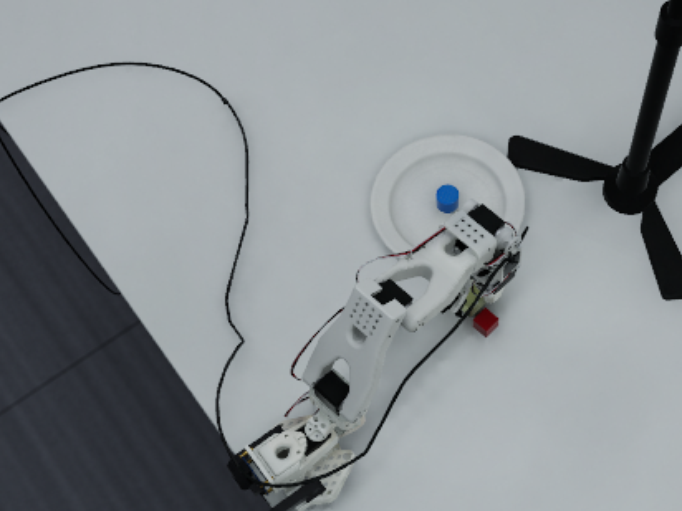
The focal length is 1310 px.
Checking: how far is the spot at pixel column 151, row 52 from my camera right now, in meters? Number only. 1.61
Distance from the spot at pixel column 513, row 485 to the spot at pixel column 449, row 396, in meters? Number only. 0.12
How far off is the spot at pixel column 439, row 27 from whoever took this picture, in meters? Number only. 1.59
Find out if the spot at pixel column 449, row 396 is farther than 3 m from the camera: No.
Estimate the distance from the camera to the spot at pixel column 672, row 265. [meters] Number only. 1.43
